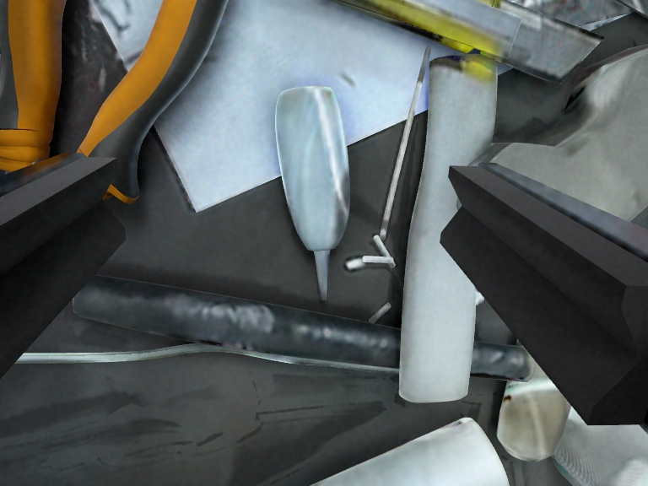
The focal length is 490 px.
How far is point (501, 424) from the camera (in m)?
0.245
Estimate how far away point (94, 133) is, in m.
0.168
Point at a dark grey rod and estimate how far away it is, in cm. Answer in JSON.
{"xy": [293, 333], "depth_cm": 20.6}
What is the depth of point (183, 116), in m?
0.194
